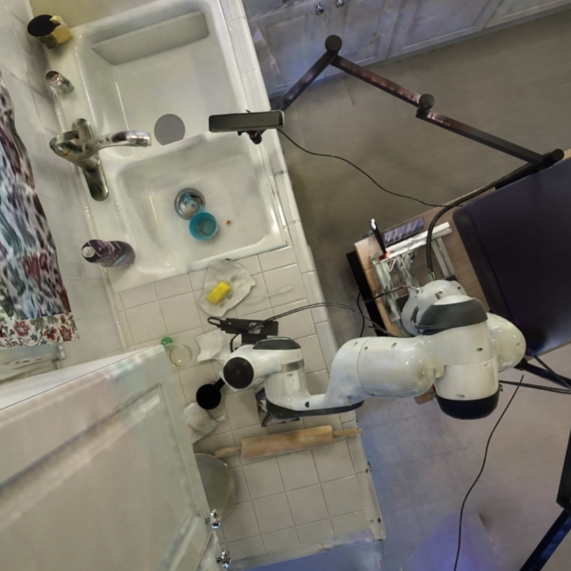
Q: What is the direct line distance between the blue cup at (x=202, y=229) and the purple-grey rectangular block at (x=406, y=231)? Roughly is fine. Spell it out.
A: seventy centimetres
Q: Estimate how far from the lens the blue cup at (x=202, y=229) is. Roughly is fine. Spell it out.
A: one hundred fifty-one centimetres
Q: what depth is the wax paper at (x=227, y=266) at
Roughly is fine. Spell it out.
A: one hundred thirty centimetres
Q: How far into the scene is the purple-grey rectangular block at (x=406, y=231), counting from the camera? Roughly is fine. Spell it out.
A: one hundred thirty-eight centimetres
